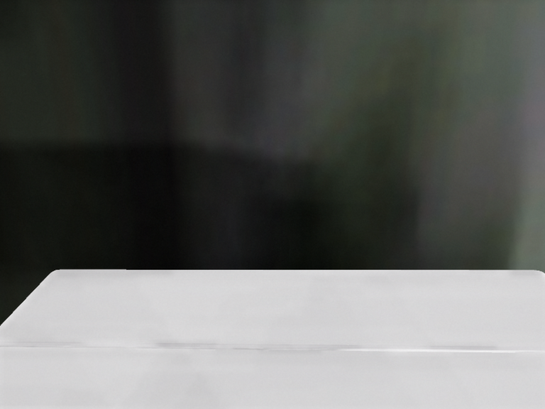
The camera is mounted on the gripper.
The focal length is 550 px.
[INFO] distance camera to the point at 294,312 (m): 0.069
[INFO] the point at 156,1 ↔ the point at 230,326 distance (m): 0.073
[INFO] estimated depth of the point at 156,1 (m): 0.110
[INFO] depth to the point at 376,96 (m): 0.114
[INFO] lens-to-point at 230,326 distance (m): 0.066
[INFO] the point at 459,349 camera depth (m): 0.060
